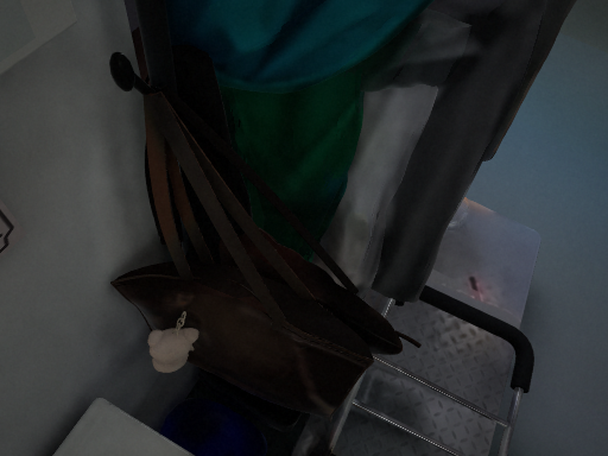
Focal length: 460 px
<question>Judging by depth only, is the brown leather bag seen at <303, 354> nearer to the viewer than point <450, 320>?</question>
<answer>Yes.</answer>
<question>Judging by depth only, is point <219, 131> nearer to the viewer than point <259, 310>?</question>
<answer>Yes.</answer>
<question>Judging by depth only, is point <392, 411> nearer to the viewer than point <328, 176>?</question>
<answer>No.</answer>
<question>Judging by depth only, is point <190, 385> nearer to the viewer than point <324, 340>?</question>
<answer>No.</answer>
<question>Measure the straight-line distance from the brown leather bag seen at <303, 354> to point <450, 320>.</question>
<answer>Looks like 0.987 m.</answer>
